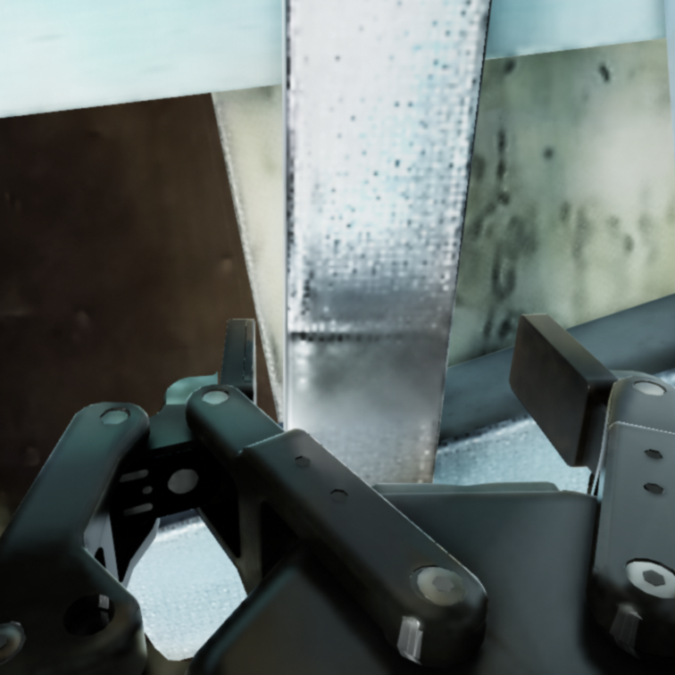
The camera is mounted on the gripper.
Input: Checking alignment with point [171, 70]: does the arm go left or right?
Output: Left
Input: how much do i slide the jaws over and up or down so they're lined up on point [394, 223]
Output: Right: 0.5 cm, up: 2.8 cm
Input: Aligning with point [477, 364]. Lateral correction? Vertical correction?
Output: Right: 6.2 cm, down: 5.3 cm
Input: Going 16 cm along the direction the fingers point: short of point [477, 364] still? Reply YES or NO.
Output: NO
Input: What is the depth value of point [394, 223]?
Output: ~17.4 cm
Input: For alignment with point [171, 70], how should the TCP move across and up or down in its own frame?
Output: Left: 5.9 cm, up: 6.6 cm
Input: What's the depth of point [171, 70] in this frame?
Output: ~18.0 cm
